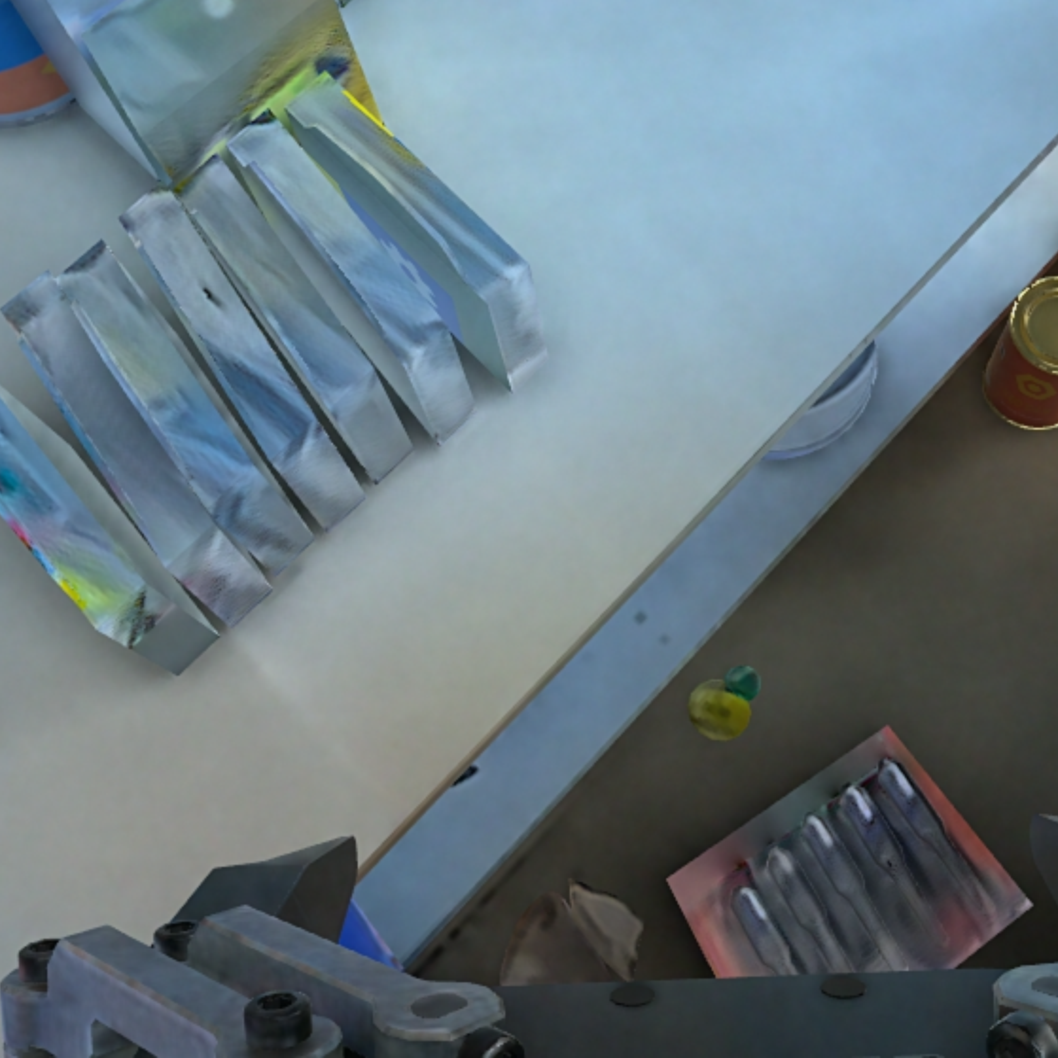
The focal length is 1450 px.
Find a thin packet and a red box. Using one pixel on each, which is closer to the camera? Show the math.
Thin packet: at (326, 250), depth ≈ 34.0 cm
Red box: at (782, 894), depth ≈ 65.0 cm
Comparison: 34.0 < 65.0
Closer to the camera: thin packet
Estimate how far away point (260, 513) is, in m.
0.337
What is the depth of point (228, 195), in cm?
34.3
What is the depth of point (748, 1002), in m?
0.135
